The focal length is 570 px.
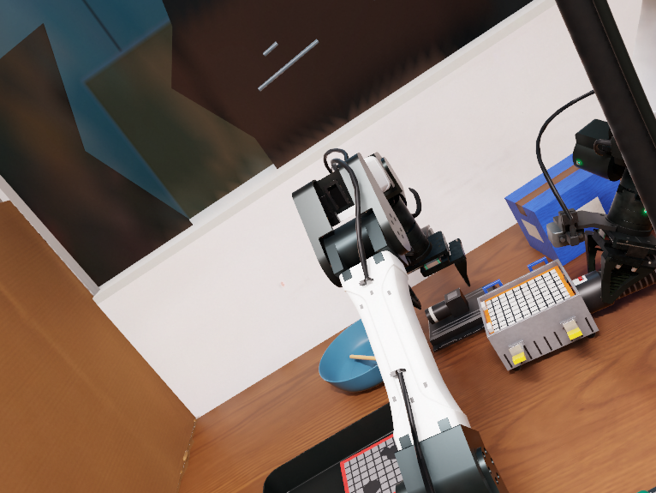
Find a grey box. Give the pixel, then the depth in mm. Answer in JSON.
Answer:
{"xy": [565, 317], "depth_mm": 761}

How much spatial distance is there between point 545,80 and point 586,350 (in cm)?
60.3

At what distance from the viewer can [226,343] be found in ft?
4.183

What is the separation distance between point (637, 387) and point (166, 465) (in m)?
0.856

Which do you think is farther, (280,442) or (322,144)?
(322,144)

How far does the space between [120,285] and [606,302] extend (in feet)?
3.080

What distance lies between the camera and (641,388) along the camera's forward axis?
0.657 metres

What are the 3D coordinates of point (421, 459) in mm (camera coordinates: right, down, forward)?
(81, 183, 484)

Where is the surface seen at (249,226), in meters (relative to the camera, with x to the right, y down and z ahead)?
(-0.162, -0.040, 1.197)

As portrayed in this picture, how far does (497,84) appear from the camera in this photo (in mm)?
1131

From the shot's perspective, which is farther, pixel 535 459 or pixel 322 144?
pixel 322 144

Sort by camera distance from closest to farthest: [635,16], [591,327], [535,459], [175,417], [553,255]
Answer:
1. [535,459]
2. [591,327]
3. [553,255]
4. [635,16]
5. [175,417]

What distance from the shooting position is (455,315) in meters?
0.988

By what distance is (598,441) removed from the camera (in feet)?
2.068

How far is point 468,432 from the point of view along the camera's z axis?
498mm

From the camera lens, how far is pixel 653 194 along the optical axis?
15.11 inches

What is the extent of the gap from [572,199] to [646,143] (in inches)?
23.90

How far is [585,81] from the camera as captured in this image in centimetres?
113.6
